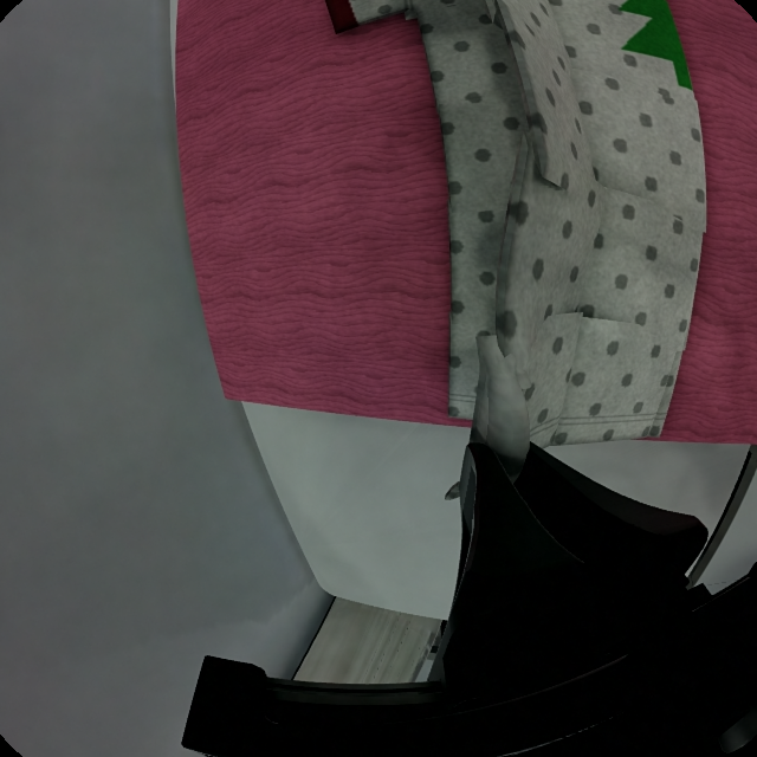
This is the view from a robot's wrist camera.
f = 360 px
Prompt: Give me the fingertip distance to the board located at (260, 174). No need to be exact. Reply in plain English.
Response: Estimated at 24 cm.

